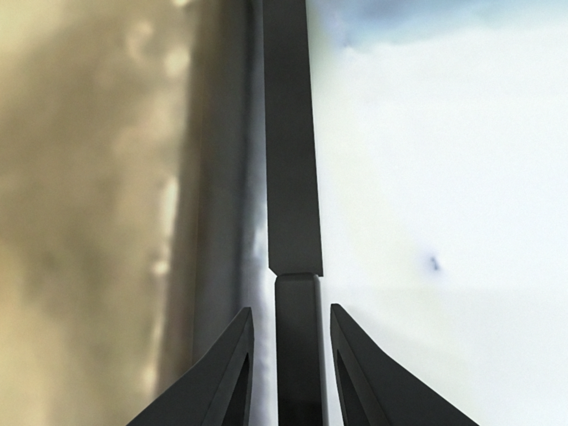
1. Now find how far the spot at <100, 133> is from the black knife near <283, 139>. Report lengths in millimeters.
Approx. 80 mm.
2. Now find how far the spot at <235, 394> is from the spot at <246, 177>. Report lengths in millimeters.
Approx. 92 mm.
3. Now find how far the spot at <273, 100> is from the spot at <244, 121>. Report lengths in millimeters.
Approx. 18 mm.
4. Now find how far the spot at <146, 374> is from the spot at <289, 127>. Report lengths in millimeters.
Approx. 115 mm.
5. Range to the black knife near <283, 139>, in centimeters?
Approx. 14.3 cm.
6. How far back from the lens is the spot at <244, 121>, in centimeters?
Approx. 15.3 cm.
